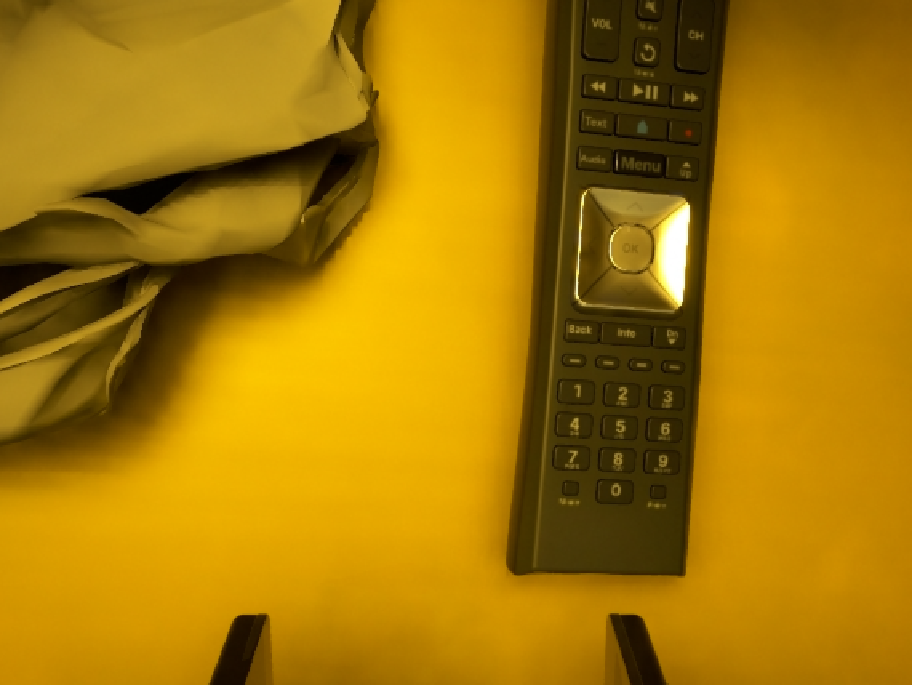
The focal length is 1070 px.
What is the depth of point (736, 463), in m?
0.336
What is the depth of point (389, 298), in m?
0.313
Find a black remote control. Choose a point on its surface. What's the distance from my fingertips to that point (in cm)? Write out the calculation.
Where the fingertips would meet: pixel (439, 649), depth ≈ 20.3 cm
Black remote control: pixel (628, 381), depth ≈ 30.3 cm
Forward = object depth - fingertip depth = 30.3 - 20.3 = 10.0 cm
Right of the fingertips ≈ 5.3 cm
Down from the fingertips ≈ -5.0 cm
Total distance = √(forward² + right² + down²) = √(10.0² + 5.3² + (-5.0)²) = 12.4 cm
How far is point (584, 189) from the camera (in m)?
0.297
